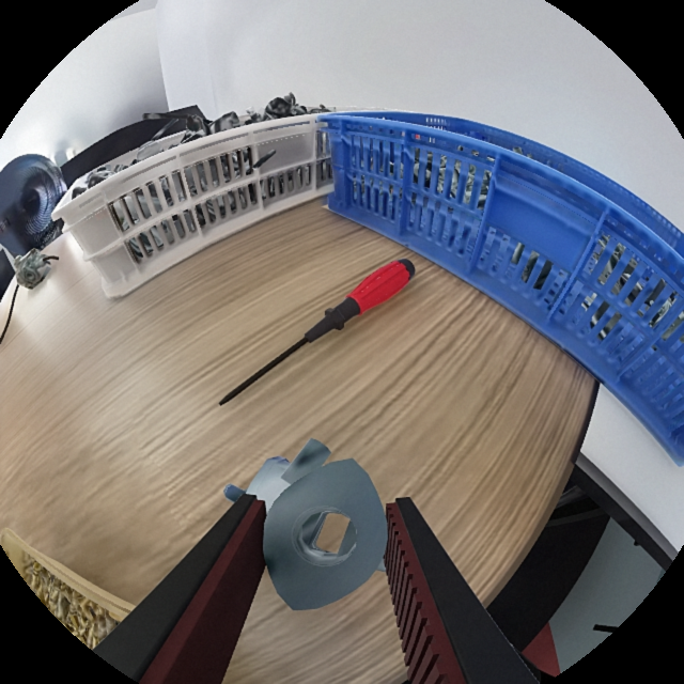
Figure out the three-component gripper-frame offset to the red handled screwdriver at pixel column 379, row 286. Answer in a sentence.
The arm brings its fingertips to the red handled screwdriver by translating the gripper 3.6 centimetres to the right, 11.1 centimetres up and 14.4 centimetres forward.

Operator question: is the white crate at pixel column 117, row 265 to the gripper's left in this view? (Y/N)
Y

fingertips—the blue crate at pixel column 571, row 228 distance? Reply in plain English.
Straight-line range from the fingertips to the blue crate at pixel column 571, row 228: 24.5 centimetres.

Advance the TCP 38 centimetres along its approach direction: would it remain short of the white crate at pixel column 117, row 265? (Y/N)
N

